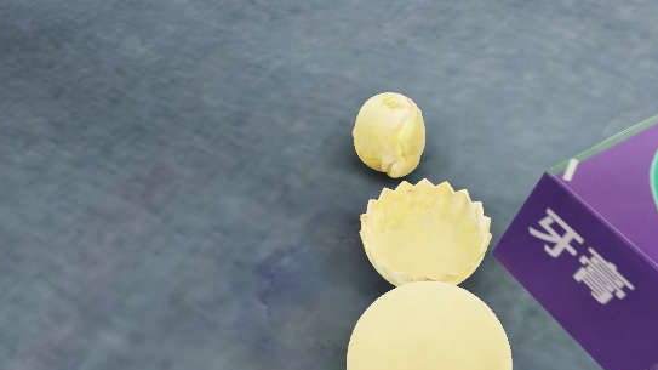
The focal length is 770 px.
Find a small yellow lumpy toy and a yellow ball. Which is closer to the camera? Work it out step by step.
Small yellow lumpy toy: at (395, 146), depth: about 31.4 cm
Yellow ball: at (464, 353), depth: about 21.5 cm
Depths: 21.5 < 31.4
Answer: yellow ball
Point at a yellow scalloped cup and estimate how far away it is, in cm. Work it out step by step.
Pixel: (392, 238)
Endpoints: (360, 234), (488, 231)
Apparent size = sqrt((488 - 360)^2 + (234 - 231)^2) = 128 px
Real size: about 4.7 cm
Distance from the camera = focal length * real size / apparent size = 770 * 4.7 / 128 = 28.3 cm
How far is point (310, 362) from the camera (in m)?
0.27
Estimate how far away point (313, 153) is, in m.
0.34
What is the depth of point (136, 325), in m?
0.28
